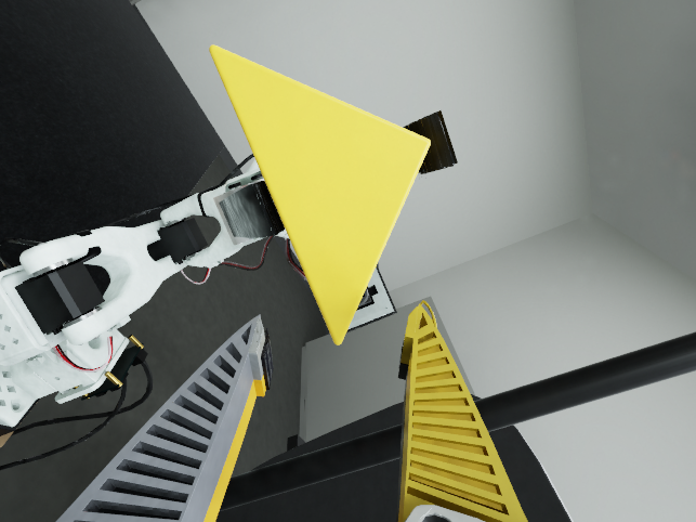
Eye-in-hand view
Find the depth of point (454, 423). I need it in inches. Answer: Around 2.8 in.
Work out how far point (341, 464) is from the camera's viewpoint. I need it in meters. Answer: Roughly 0.167 m.
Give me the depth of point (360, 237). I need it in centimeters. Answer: About 10.4 cm.
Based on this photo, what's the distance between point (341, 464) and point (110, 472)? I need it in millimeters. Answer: It's about 123 mm.
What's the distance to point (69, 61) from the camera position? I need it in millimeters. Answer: That's 429 mm.
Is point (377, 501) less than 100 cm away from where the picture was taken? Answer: yep
